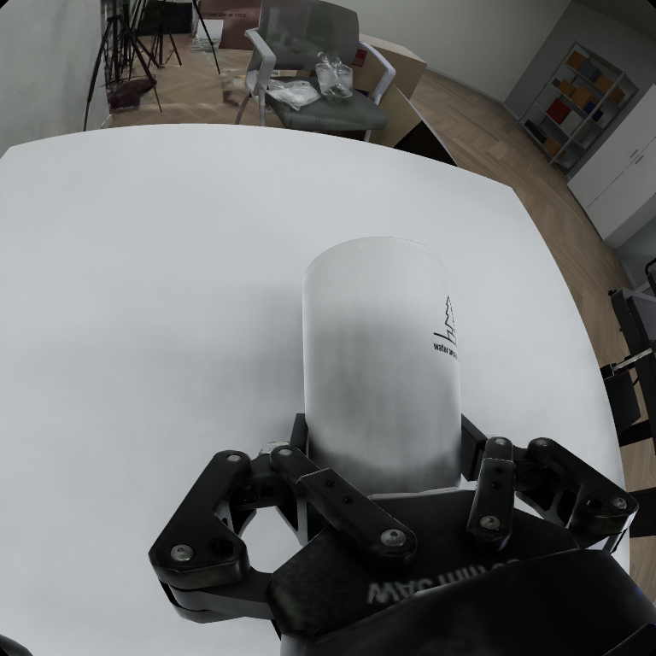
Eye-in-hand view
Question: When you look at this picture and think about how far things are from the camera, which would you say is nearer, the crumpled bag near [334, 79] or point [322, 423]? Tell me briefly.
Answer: It looks like point [322, 423] is nearer.

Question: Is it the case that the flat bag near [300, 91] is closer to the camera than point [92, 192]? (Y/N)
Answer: N

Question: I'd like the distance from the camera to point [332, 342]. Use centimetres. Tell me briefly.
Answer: 13.2 centimeters.

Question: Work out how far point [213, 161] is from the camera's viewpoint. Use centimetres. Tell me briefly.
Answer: It's about 28.1 centimeters away.

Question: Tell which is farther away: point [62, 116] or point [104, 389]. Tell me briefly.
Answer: Point [62, 116], it's more distant.

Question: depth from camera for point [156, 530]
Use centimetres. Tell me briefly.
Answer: Approximately 13.8 centimeters.

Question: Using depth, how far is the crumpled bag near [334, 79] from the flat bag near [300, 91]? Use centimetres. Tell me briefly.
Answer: I'd say 14.6 centimeters.

